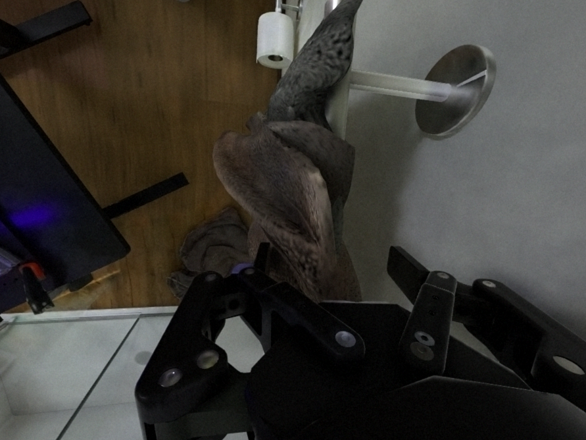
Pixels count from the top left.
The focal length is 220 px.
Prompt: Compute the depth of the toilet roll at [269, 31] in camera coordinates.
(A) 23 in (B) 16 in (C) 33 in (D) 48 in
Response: (A)

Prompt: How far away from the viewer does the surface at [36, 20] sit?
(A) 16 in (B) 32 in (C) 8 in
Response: (B)

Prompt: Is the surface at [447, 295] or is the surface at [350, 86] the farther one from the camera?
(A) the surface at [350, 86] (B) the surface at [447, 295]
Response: (A)

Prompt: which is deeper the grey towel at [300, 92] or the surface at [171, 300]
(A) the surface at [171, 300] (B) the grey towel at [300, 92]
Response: (A)

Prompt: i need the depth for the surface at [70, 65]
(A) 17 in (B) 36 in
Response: (B)

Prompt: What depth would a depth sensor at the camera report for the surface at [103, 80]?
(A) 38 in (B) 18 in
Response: (A)

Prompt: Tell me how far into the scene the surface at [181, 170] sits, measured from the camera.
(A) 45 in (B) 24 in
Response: (A)

